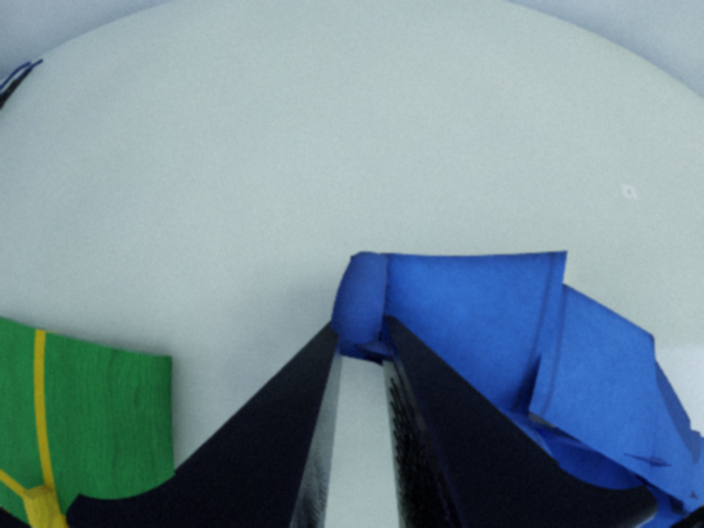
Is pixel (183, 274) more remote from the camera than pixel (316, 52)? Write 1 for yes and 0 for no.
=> 0
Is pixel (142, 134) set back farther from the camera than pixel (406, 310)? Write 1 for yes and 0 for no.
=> 1
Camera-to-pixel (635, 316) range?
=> ~6.6 in
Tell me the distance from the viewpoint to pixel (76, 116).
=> ~8.4 in
